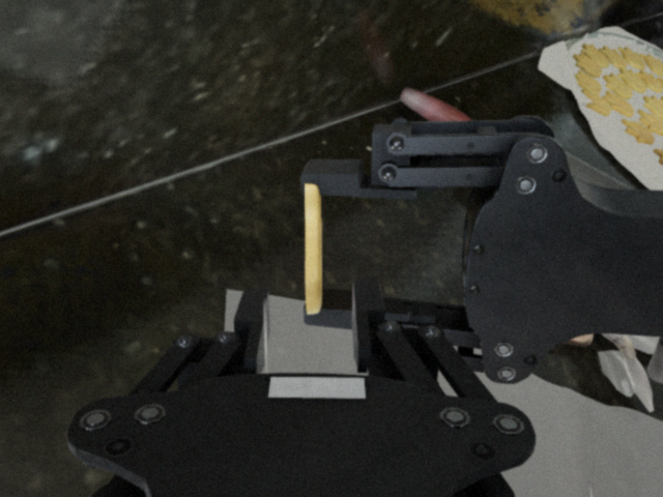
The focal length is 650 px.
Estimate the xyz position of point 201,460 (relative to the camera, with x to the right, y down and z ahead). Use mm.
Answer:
(-23, 38, 116)

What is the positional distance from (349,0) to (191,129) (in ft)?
0.46

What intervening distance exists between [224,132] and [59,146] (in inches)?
5.22

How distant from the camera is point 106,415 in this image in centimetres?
12.7

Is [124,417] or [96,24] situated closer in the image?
[124,417]

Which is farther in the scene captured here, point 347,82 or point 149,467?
point 347,82

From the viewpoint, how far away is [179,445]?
120mm

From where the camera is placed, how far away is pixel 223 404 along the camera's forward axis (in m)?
0.13

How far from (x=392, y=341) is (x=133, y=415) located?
0.06m

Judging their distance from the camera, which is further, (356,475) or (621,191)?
(621,191)

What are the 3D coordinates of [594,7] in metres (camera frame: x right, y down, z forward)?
(0.344, -0.315, 0.852)

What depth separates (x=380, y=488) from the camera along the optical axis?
11.1cm

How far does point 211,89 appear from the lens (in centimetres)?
41.8

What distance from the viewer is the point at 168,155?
0.44 metres

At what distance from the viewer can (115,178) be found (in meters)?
0.42

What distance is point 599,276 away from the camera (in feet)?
0.68

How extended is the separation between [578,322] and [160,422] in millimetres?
146
